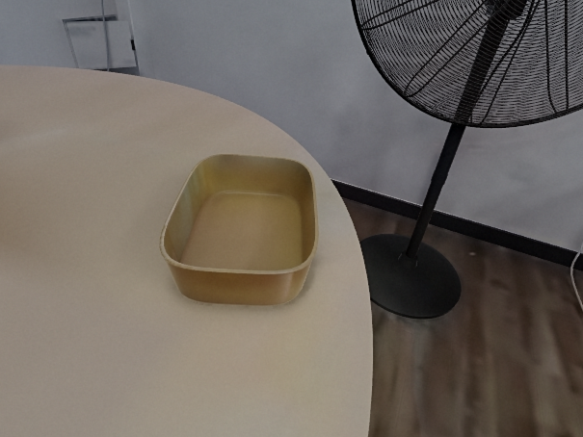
Out of the yellow shallow dish @ (259, 200) and the surface at (147, 135), the one further from the camera is the surface at (147, 135).
From the look of it, the surface at (49, 166) is 40.4 centimeters from the camera.
Comparing the surface at (74, 375) and the surface at (440, 162), the more distant object is the surface at (440, 162).
The camera's distance to the surface at (37, 326) comes out to 24.5 centimeters.
